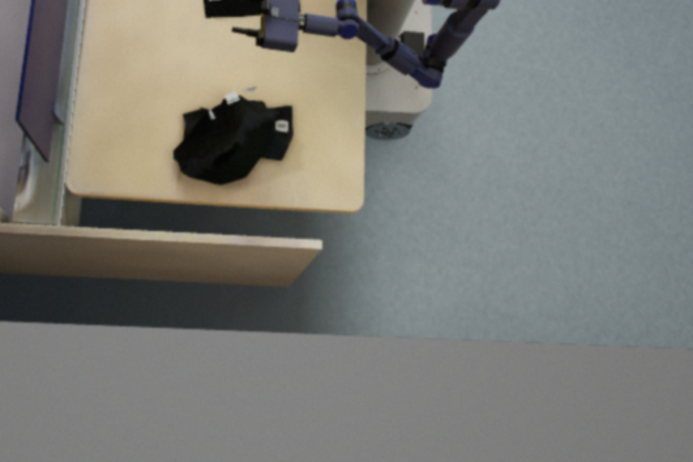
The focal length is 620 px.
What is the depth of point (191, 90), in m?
1.90
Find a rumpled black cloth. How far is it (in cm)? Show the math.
Location: (282, 140)
Edges: (274, 160), (284, 105)
Span in the image = √((284 − 274)² + (160 − 105)²) = 56 px
Physical span ≈ 17.8 cm
Depth = focal length × physical span ÷ span in the image = 620 × 17.8 ÷ 56 = 197.1 cm
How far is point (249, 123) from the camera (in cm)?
179.7
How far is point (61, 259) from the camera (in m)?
2.07
